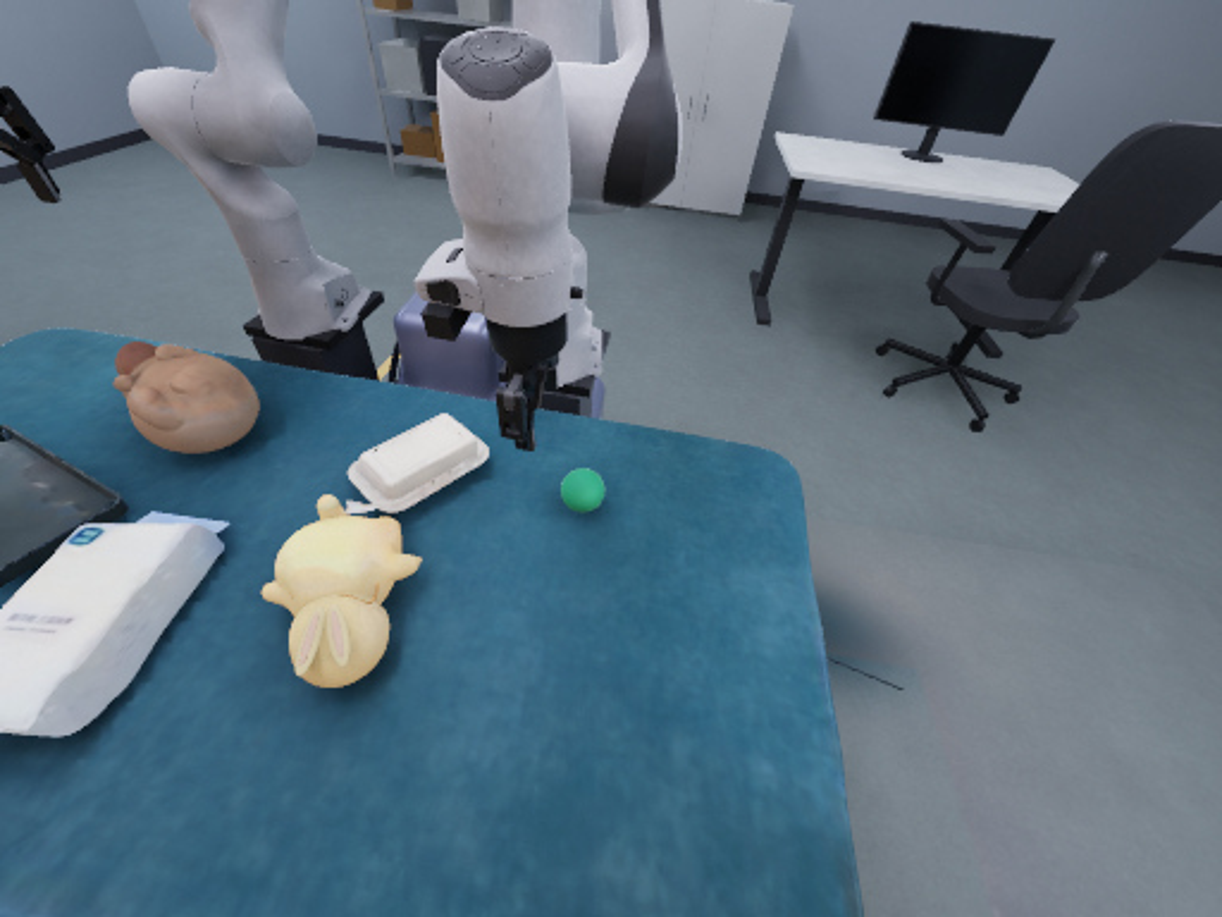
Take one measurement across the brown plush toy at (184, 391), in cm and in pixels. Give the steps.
Physical size ~ 14.2 cm
Opposite edges: (165, 448), (198, 352)
Size in pixels = sqrt((198 - 165)**2 + (448 - 352)**2) = 102 px
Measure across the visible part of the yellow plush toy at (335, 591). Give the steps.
Physical size ~ 21.3 cm
Opposite edges: (300, 675), (373, 503)
Size in pixels = sqrt((373 - 300)**2 + (675 - 503)**2) = 187 px
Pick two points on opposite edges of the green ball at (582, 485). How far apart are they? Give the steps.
Physical size ~ 6.2 cm
Opposite edges: (582, 468), (582, 513)
Size in pixels = 513 - 468 = 45 px
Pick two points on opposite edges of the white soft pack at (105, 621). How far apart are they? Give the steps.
Physical size ~ 13.5 cm
Opposite edges: (36, 572), (147, 651)
Size in pixels = sqrt((147 - 36)**2 + (651 - 572)**2) = 136 px
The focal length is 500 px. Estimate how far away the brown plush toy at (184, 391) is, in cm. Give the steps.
Depth = focal length * physical size / size in pixels = 500 * 14.2 / 102 = 69.6 cm
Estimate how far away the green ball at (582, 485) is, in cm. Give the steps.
Depth = focal length * physical size / size in pixels = 500 * 6.2 / 45 = 68.9 cm
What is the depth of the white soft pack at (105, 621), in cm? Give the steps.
Depth = focal length * physical size / size in pixels = 500 * 13.5 / 136 = 49.6 cm
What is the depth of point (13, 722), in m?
0.419
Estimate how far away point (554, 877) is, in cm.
42.8
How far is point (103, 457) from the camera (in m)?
0.710
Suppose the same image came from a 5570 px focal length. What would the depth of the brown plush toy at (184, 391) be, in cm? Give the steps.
Depth = focal length * physical size / size in pixels = 5570 * 14.2 / 102 = 775.4 cm
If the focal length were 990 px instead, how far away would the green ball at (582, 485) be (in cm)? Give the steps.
Depth = focal length * physical size / size in pixels = 990 * 6.2 / 45 = 136.4 cm
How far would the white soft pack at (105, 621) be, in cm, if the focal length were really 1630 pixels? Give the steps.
Depth = focal length * physical size / size in pixels = 1630 * 13.5 / 136 = 161.8 cm
